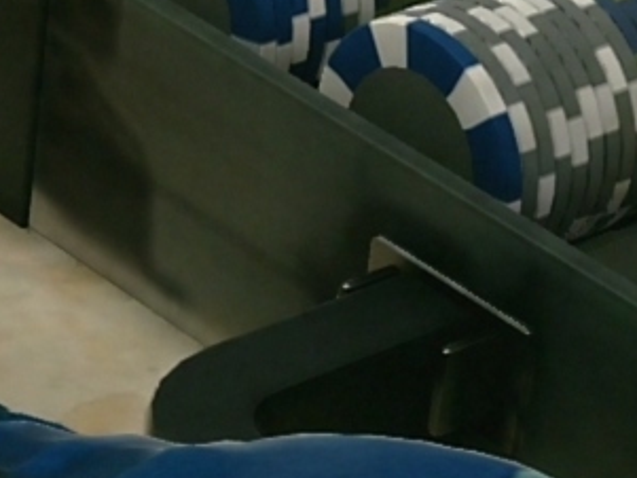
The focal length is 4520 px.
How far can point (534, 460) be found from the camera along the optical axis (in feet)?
2.048

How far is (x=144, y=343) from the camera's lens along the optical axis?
2.210 feet

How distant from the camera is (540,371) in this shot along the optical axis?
618 mm

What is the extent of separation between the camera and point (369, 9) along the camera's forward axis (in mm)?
676

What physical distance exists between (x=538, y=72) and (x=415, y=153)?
2.2 cm

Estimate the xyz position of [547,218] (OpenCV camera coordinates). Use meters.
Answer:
(0.032, -0.003, 0.641)

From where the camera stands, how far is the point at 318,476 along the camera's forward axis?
47.5 centimetres

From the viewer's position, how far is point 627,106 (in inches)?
25.43

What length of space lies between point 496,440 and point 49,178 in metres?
0.099

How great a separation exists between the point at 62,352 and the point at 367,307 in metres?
0.069

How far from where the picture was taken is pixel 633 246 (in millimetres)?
645

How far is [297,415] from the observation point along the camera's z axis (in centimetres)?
60.0

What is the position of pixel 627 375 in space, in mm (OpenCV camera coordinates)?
(41, 18, 606)

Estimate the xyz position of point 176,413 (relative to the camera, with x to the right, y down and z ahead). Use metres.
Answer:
(-0.018, 0.023, 0.587)

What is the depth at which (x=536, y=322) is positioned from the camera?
2.022 feet

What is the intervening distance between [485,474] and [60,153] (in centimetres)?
22.5
